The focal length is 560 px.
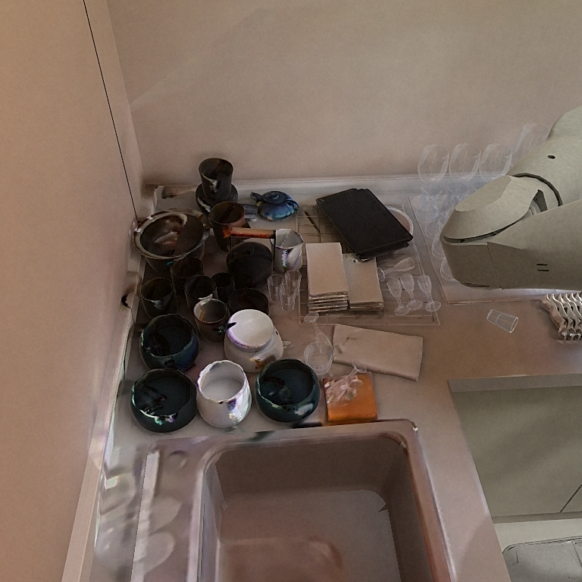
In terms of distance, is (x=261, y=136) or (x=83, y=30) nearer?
(x=83, y=30)

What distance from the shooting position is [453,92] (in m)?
1.279

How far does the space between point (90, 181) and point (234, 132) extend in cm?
45.9

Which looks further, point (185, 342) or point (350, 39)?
point (350, 39)

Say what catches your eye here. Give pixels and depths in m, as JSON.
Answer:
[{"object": "beige rectangular plate", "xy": [325, 271], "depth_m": 1.153}, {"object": "large dark bowl", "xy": [189, 231], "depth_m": 1.282}, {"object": "black tea cup", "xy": [161, 301], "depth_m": 1.085}, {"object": "little goblet", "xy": [336, 389], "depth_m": 0.972}, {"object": "wine glass", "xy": [436, 169], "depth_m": 1.292}, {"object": "dark teal bowl", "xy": [292, 395], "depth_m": 0.997}]

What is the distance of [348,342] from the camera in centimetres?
107.2

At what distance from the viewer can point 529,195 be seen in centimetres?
70.2

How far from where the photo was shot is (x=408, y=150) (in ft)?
4.521

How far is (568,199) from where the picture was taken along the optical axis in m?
0.758

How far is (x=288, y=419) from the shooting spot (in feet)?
3.117

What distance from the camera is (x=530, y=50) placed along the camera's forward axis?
1.220 m

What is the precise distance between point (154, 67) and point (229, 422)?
763mm

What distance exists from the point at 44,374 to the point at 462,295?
2.681ft

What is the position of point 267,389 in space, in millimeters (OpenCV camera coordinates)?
(-41, 175, 1007)

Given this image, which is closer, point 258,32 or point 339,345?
point 339,345

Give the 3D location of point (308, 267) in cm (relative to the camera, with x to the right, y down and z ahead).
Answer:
(3.7, -4.8, 116.2)

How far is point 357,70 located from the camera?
1.229 m

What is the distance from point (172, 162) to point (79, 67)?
0.451 meters
